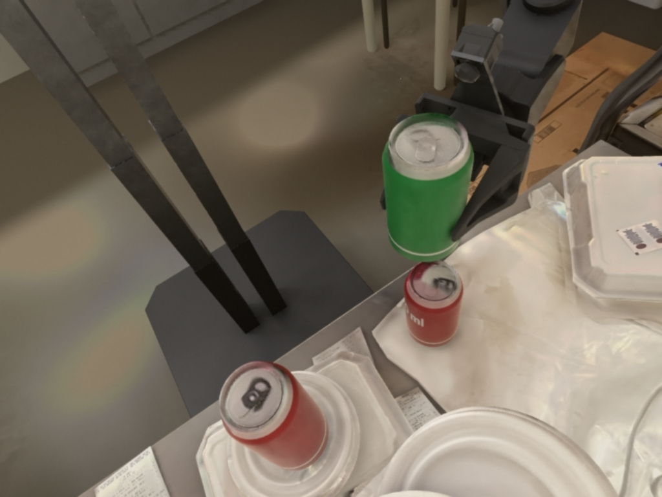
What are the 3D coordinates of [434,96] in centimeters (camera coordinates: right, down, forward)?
(9.0, -13.3, 37.4)

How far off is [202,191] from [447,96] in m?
1.602

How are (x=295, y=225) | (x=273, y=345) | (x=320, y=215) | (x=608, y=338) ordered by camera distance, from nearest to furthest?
(x=608, y=338) < (x=273, y=345) < (x=295, y=225) < (x=320, y=215)

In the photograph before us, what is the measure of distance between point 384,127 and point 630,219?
1.586m

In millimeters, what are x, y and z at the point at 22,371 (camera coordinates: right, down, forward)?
(-1160, 460, 1611)

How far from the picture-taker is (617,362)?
1.579ft

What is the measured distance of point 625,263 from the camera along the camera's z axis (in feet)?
1.647

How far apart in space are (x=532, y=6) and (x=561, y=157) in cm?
155.1

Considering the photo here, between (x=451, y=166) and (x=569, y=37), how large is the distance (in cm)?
22.3

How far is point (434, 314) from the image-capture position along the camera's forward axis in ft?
1.535

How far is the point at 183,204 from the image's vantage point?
196.6cm

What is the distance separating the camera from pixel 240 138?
216.3cm

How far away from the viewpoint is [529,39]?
1.233ft

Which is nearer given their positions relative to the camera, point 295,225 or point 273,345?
point 273,345

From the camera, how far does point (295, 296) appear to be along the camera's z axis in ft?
4.247

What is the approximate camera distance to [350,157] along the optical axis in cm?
195.0

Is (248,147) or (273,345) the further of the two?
(248,147)
